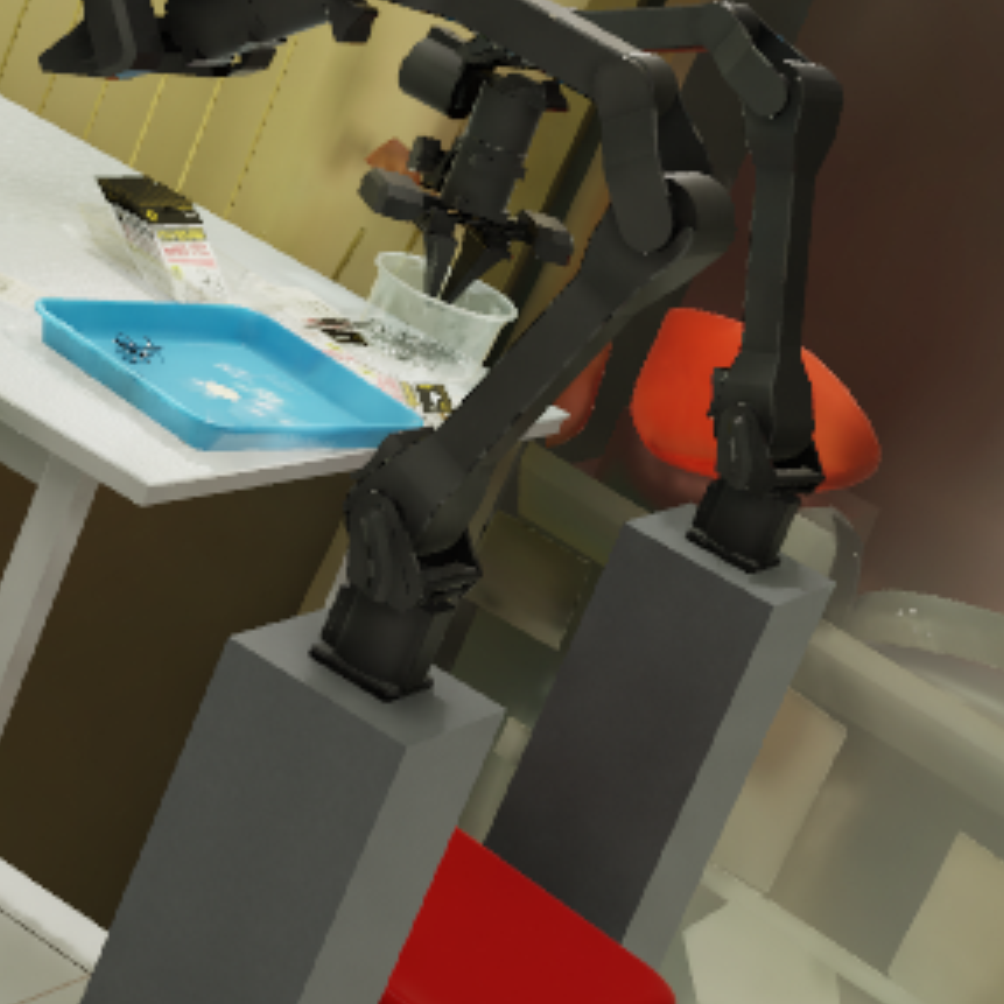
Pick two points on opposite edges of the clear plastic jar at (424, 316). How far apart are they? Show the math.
Physical size ≈ 11.2 cm
Endpoints: (371, 296), (492, 343)
Apparent size = √((492 − 371)² + (343 − 296)²) = 130 px
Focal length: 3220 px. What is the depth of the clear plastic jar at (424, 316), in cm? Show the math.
Depth = focal length × physical size ÷ apparent size = 3220 × 11.2 ÷ 130 = 277.4 cm
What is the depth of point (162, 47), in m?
2.065
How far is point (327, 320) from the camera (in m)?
2.737
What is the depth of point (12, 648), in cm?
234.8
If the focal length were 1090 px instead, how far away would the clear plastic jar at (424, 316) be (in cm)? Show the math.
Depth = focal length × physical size ÷ apparent size = 1090 × 11.2 ÷ 130 = 93.9 cm
